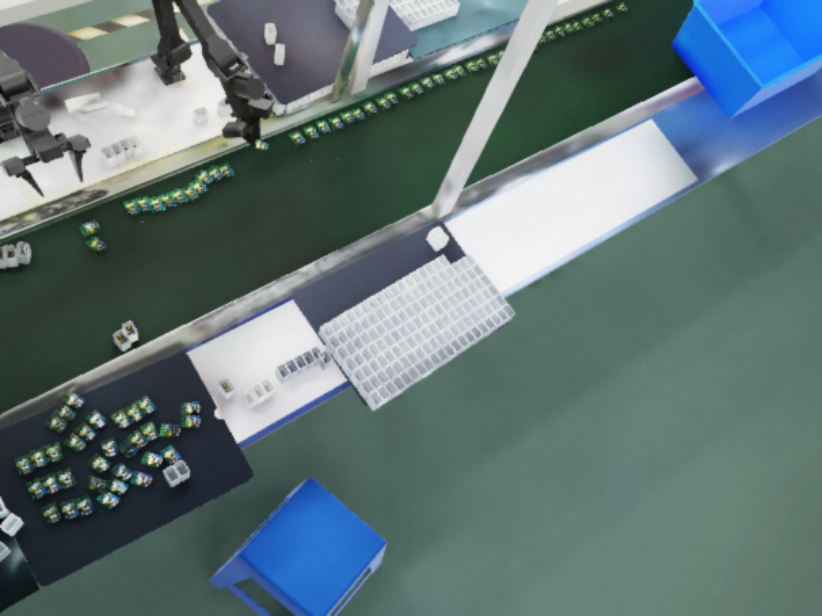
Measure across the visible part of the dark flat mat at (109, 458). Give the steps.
Actual size ≈ 34.8 cm
Endpoints: (81, 405), (148, 533)
Apparent size = √((148 - 81)² + (533 - 405)²) = 144 px
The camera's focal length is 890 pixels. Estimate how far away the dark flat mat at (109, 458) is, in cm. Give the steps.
Depth = focal length · actual size / apparent size = 890 · 34.8 / 144 = 215.1 cm
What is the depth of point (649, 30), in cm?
328.6
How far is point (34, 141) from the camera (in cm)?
197.4
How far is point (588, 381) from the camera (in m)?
3.482
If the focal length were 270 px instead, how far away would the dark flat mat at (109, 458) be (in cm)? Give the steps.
Depth = focal length · actual size / apparent size = 270 · 34.8 / 144 = 65.2 cm
